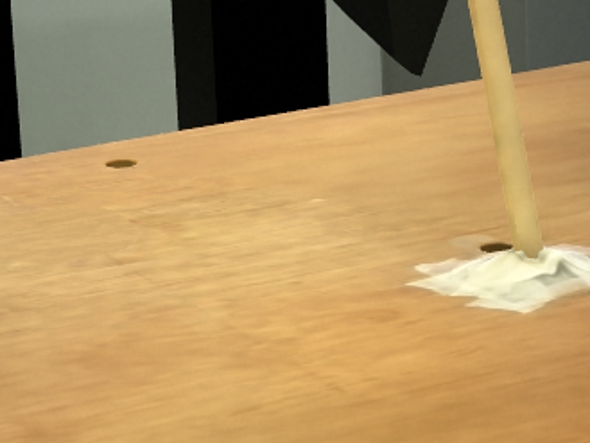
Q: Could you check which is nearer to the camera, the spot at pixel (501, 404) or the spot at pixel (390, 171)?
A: Looks like the spot at pixel (501, 404).
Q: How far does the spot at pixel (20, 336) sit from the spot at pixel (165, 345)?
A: My estimate is 34 mm.
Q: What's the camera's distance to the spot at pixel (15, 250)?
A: Roughly 631 mm.
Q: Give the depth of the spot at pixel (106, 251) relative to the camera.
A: It's about 626 mm away.
